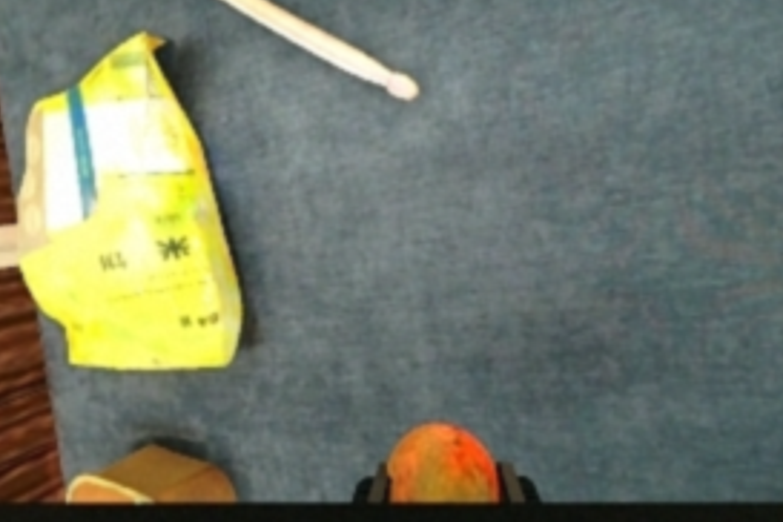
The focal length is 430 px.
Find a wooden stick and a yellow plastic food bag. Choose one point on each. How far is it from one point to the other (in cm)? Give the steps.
Wooden stick: at (394, 81), depth ≈ 25.7 cm
Yellow plastic food bag: at (113, 164), depth ≈ 29.0 cm
Offset in the image plane ≈ 19.6 cm
Depth offset = 29.0 − 25.7 = 3.3 cm
Total distance = √(offset in the image plane² + depth offset²) = √(19.6² + 3.3²) = 19.9 cm
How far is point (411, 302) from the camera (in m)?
0.28
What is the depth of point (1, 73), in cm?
40.3
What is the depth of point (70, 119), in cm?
32.0
